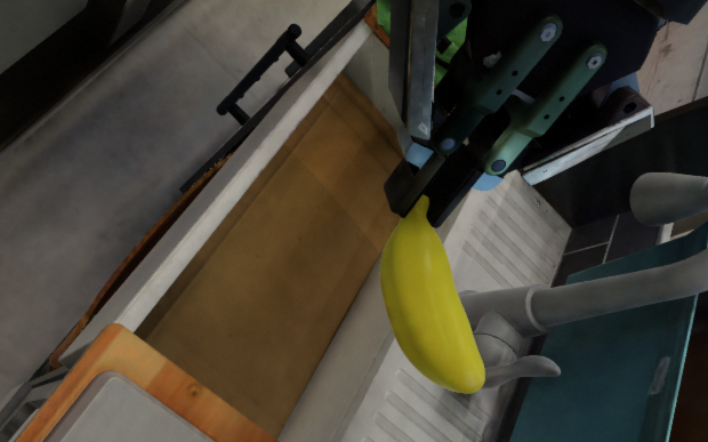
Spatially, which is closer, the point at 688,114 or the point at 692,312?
the point at 692,312

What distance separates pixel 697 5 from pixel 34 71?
87.3cm

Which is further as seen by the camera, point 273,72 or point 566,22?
point 273,72

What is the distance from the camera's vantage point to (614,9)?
230 mm

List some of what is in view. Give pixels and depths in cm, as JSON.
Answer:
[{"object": "yellow banana", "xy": [434, 336], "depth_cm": 26.5}, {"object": "grey faucet", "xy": [660, 190], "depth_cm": 41.1}]

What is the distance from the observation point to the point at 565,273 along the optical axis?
1.792 feet

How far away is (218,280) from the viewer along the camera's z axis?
0.463 metres

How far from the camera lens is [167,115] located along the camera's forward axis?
3.331 ft

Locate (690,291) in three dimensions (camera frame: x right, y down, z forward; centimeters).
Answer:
(18.4, 3.9, 33.6)

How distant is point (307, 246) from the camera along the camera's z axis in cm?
52.3

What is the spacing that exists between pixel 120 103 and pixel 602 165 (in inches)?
29.58

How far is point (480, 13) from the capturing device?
0.743 ft

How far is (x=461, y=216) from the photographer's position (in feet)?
1.677

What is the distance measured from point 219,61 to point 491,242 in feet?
2.445

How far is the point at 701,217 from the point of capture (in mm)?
1104

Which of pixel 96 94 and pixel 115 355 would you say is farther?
pixel 96 94

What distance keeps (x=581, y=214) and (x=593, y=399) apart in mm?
236

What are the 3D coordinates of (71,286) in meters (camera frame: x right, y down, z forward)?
(-0.401, 0.092, 0.860)
